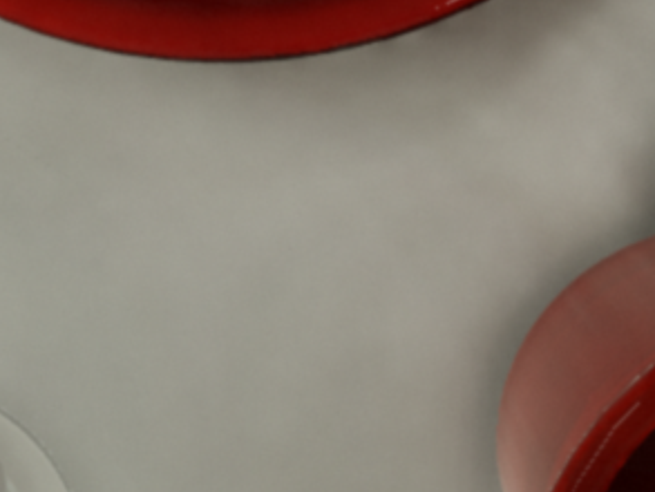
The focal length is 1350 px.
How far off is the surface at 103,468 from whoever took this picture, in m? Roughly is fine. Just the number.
0.26
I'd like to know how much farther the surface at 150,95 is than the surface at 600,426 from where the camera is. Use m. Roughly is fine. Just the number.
0.07
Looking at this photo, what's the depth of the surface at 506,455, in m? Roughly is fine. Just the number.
0.24
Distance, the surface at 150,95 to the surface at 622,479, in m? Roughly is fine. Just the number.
0.11
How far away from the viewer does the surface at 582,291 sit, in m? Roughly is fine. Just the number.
0.24
